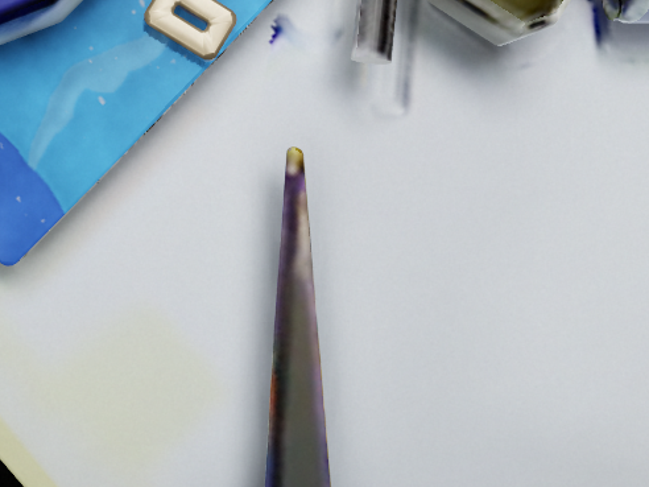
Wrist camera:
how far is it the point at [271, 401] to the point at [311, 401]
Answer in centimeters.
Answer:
around 0.6 cm
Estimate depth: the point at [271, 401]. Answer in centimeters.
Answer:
around 13.8 cm
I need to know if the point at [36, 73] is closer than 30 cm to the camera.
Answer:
yes
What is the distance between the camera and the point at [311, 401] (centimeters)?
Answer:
around 13.8 cm
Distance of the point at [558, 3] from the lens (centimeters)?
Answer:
around 13.7 cm
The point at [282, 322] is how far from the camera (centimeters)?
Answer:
around 13.7 cm
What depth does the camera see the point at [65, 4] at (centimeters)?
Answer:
around 12.4 cm
